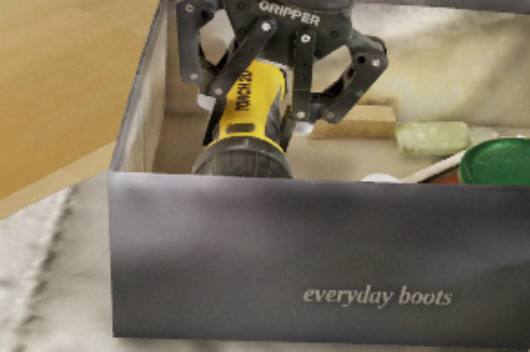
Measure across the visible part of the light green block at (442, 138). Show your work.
Real span: about 5.8 cm
Edge pixels: (397, 140), (471, 137)
Span in the image = sqrt((471 - 397)^2 + (140 - 137)^2) = 74 px
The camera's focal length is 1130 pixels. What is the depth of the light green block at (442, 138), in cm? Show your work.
Depth = focal length * real span / span in the image = 1130 * 5.8 / 74 = 88.6 cm
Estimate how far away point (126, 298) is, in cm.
64.8
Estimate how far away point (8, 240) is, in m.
0.740
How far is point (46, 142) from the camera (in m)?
2.188
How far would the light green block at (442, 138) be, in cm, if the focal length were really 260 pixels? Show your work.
Depth = focal length * real span / span in the image = 260 * 5.8 / 74 = 20.4 cm
